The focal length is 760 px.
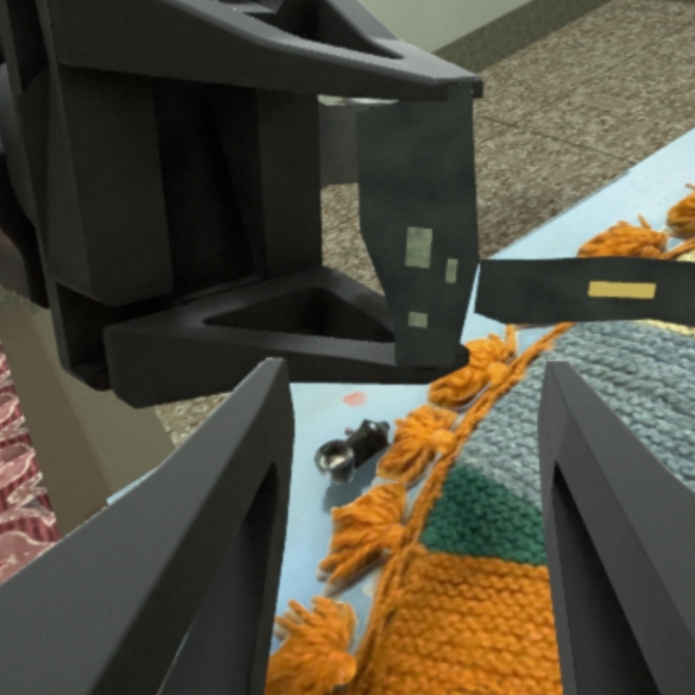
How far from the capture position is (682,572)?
0.061 metres

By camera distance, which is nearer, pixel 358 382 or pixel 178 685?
pixel 178 685

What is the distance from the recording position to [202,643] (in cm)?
9.7

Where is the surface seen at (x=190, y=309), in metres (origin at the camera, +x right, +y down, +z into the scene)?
(-0.037, -0.009, 0.186)

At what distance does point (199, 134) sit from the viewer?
206mm

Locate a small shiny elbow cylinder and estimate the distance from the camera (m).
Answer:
(351,456), 0.297 m

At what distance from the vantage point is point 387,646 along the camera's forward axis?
0.236 metres

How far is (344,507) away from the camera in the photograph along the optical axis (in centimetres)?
28.4

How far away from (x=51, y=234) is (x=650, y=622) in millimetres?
160

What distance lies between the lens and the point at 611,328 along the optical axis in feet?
1.023

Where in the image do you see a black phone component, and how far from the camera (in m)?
(434, 270), 0.138 m

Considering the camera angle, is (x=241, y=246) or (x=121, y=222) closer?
(x=121, y=222)

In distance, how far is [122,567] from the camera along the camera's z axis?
6.5 cm

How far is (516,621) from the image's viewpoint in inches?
8.92

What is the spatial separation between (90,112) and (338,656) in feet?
0.550

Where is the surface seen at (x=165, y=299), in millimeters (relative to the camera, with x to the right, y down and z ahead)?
(-49, -13, 213)

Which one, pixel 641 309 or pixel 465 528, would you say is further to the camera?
pixel 465 528

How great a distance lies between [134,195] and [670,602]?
14.7 centimetres

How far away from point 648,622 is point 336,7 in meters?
0.141
